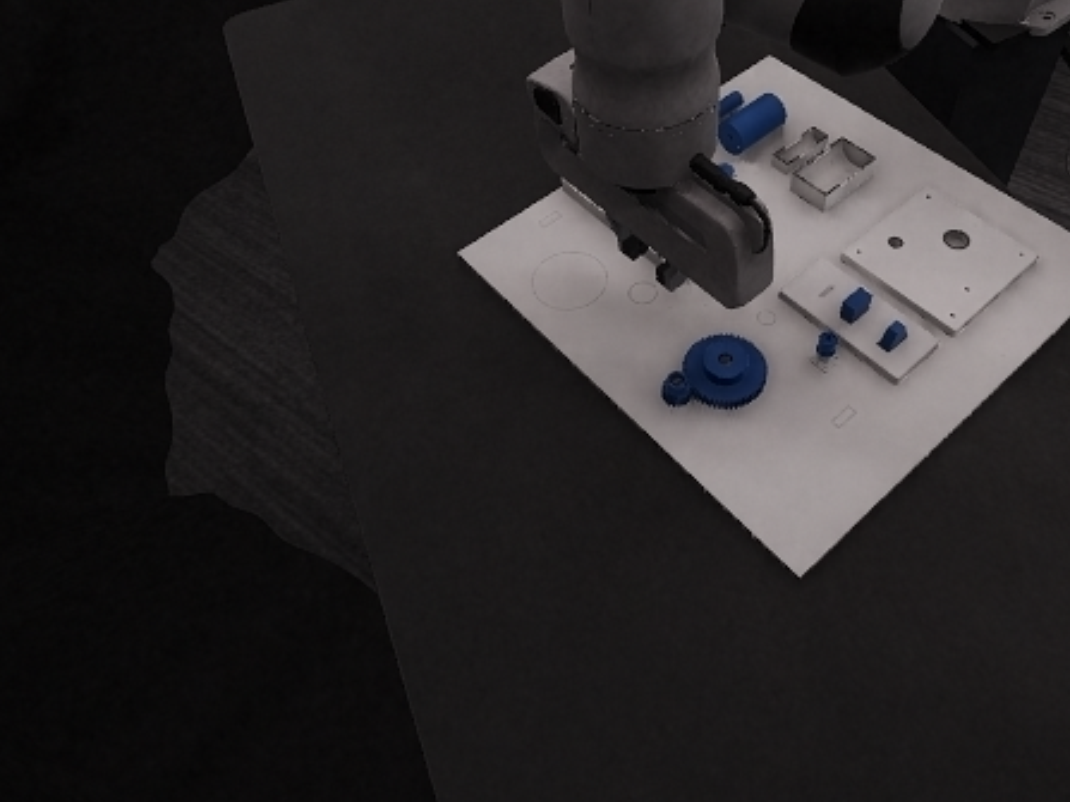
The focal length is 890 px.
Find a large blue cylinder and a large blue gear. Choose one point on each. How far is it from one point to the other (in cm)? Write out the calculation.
Large blue cylinder: pixel (748, 120), depth: about 79.4 cm
Large blue gear: pixel (709, 369), depth: about 64.8 cm
Gap in the image plane: about 21.8 cm
Depth gap = 79.4 - 64.8 = 14.6 cm
Straight-line distance = sqrt(gap in the image plane^2 + depth gap^2) = sqrt(21.8^2 + 14.6^2) = 26.2 cm
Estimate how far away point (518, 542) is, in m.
0.602
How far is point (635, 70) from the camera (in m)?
0.473
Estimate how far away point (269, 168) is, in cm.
84.2
